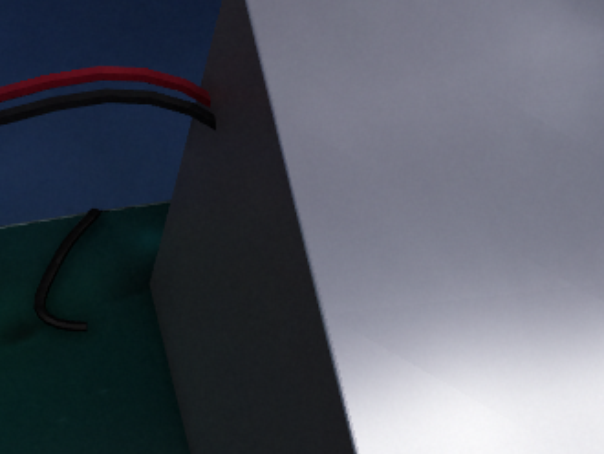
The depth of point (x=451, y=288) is 29.3 centimetres.
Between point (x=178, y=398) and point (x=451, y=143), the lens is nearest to point (x=451, y=143).
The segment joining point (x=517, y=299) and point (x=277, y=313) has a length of 9.2 centimetres.
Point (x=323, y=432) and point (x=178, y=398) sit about 30.0 centimetres from each other.
